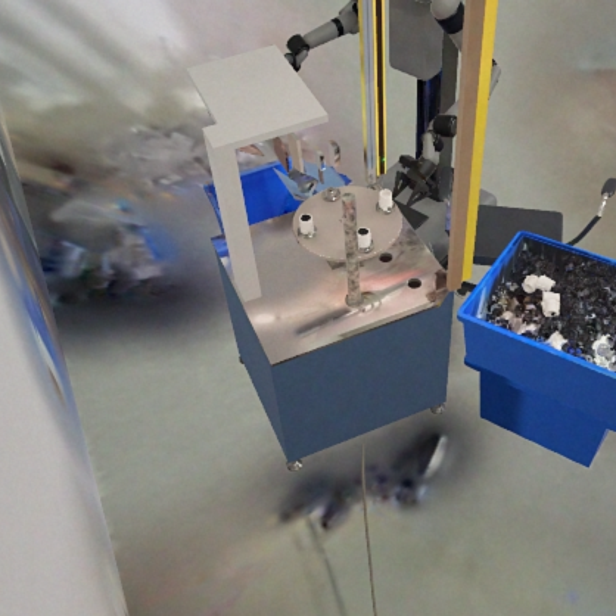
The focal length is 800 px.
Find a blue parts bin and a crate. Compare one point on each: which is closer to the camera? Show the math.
Blue parts bin: at (568, 386), depth ≈ 224.4 cm
Crate: at (523, 413), depth ≈ 253.3 cm
Depths: 224.4 < 253.3
Answer: blue parts bin
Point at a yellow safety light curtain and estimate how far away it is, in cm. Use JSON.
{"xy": [464, 142], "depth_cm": 186.3}
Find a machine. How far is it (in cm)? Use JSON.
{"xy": [333, 341], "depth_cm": 214.3}
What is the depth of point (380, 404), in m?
2.516
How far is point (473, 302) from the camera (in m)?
2.315
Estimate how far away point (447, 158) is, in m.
3.070
